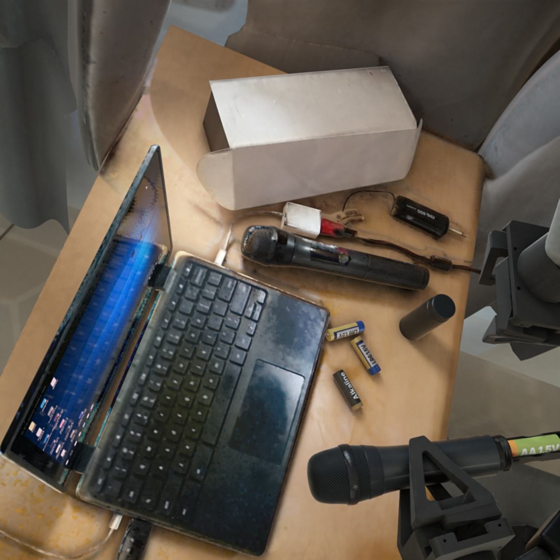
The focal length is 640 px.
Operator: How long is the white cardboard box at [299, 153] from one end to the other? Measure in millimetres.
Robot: 280
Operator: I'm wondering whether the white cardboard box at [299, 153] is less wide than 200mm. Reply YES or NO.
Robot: YES
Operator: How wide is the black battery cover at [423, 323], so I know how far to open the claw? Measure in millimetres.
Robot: 34
